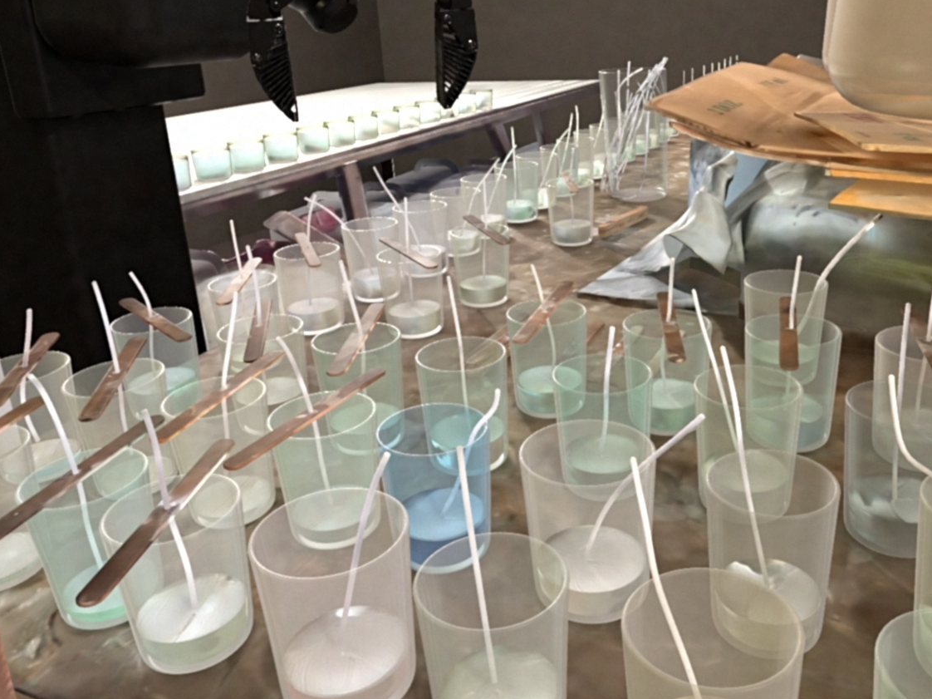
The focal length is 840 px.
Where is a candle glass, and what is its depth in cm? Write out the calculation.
Location: (345, 597)
Edges: (263, 614), (411, 579)
Size in pixels = √((411 − 263)² + (614 − 579)²) = 152 px
True size ≈ 5.7 cm
Depth = focal length × true size / size in pixels = 840 × 5.7 / 152 = 31.5 cm
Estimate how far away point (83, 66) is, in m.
0.756
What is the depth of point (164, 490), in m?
0.355
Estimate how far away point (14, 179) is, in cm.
80.7
